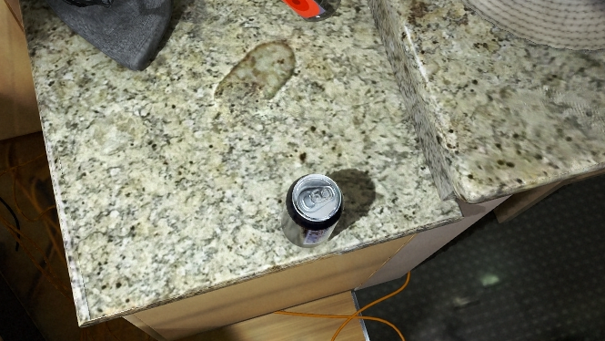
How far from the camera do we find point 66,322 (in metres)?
1.62

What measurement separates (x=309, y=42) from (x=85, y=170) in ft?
1.14

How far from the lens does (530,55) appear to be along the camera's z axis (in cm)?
83.5

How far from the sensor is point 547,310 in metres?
1.73

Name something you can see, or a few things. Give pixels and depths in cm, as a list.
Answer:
- drink can (309, 193): 75.5 cm

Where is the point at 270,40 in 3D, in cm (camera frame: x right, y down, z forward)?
(-4.4, -18.0, 94.2)

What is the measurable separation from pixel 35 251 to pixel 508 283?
1183 millimetres

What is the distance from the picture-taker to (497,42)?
32.94 inches

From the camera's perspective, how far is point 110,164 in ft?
2.85

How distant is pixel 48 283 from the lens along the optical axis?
1.65 metres

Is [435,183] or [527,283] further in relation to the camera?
[527,283]

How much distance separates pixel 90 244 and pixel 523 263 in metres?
1.25

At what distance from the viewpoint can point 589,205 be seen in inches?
71.92

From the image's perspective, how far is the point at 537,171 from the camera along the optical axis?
788 millimetres

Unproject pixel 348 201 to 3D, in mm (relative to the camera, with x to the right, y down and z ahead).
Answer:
(60, 39, 879)

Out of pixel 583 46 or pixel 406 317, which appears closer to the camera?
pixel 583 46

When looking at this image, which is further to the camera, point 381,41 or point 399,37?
point 381,41

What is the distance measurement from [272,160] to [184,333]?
70.7 centimetres
